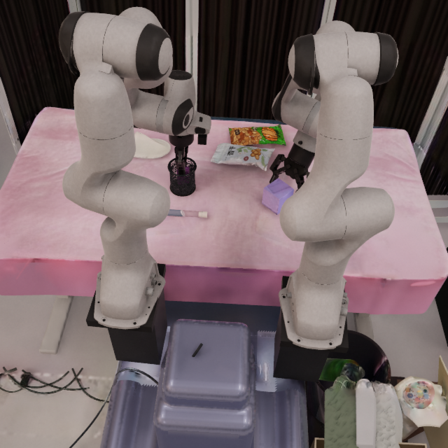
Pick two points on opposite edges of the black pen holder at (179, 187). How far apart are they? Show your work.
Real size ~ 7.9 cm
Edges: (170, 177), (195, 177)
Apparent size = 195 - 170 = 25 px
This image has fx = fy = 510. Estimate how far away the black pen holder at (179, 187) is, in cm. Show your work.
Depth = focal length * real size / apparent size = 510 * 7.9 / 25 = 161.2 cm
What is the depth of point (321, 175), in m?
1.047
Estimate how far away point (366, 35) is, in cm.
100.8
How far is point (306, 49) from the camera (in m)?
1.002
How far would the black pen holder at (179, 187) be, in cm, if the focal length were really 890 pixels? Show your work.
Depth = focal length * real size / apparent size = 890 * 7.9 / 25 = 281.2 cm
